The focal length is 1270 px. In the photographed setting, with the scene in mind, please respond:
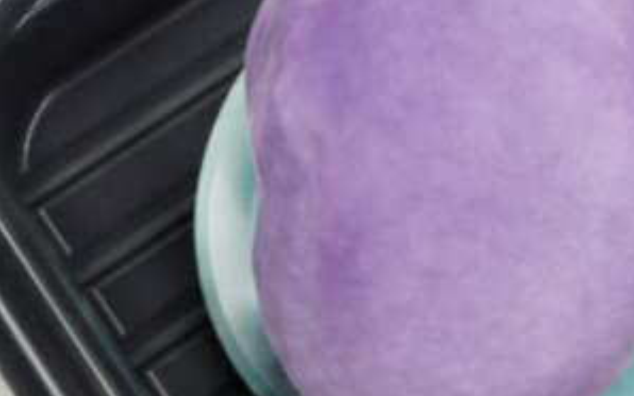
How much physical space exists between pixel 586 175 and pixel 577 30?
20mm

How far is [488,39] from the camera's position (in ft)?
0.539

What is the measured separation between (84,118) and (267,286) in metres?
0.070

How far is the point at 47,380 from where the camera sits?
19.3 centimetres

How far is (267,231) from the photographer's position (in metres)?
0.182

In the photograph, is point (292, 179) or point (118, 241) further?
point (118, 241)

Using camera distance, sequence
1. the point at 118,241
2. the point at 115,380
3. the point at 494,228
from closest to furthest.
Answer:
1. the point at 494,228
2. the point at 115,380
3. the point at 118,241

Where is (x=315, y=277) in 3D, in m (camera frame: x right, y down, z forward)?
(0.000, 0.011, 0.171)

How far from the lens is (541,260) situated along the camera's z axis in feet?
0.536

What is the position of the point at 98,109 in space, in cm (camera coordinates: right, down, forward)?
(-4.0, -1.6, 23.6)

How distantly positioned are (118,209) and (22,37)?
0.112 ft

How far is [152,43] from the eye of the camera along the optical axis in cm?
23.9

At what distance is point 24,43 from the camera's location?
0.723ft

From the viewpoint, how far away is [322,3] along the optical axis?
0.175 metres

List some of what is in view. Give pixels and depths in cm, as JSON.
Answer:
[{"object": "purple plush toy", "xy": [411, 124], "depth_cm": 16.3}]

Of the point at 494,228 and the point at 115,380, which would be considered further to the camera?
the point at 115,380

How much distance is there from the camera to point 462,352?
166 millimetres

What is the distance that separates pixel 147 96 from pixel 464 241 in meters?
0.091
